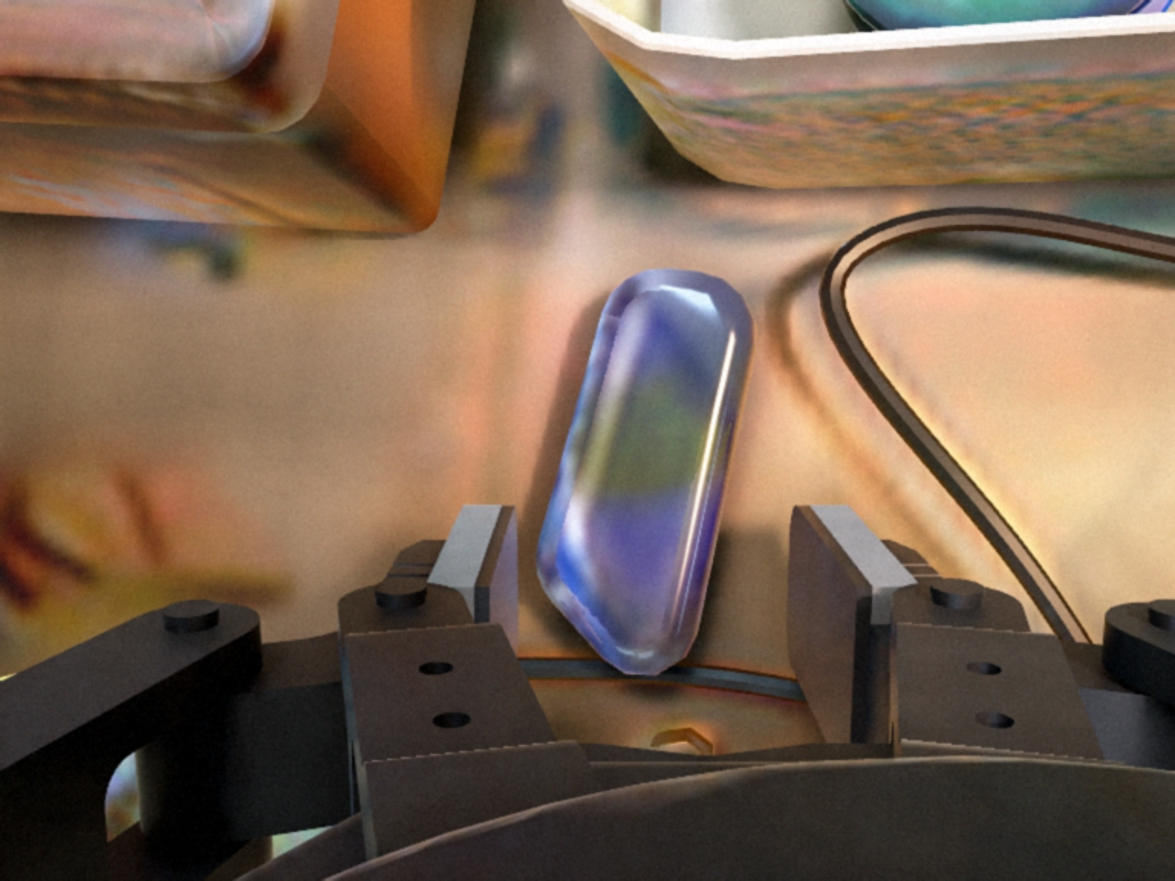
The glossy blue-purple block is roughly 24 mm across.
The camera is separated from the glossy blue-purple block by 171 mm.
